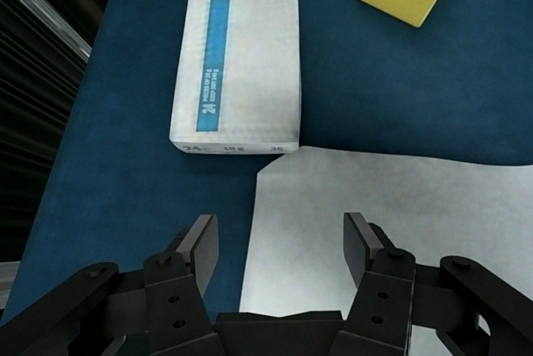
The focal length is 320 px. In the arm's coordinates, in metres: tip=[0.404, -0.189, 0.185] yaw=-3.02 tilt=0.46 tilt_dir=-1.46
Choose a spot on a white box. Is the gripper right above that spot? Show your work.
White box: pixel (231, 44)
Where the gripper would land: (281, 238)
Error right in the picture ≈ -0.040 m
Error up in the picture ≈ 0.153 m
Picture right, in the arm's axes = (cos(yaw), sin(yaw)) = (cos(-3.02), sin(-3.02)) = (-0.993, -0.121)
Picture up, in the arm's axes = (-sin(yaw), cos(yaw)) = (0.121, -0.993)
Move = error right × picture right + error up × picture up = -0.040 × (-0.993, -0.121) + 0.153 × (0.121, -0.993) = (0.058, -0.147) m
Target = tip + move = (0.404, -0.189) + (0.058, -0.147) = (0.462, -0.336) m
Distance to move = √(0.058² + (-0.147)²) = 0.158 m
Lined up (within 0.02 m)? 0.158 ≥ 0.02, so no
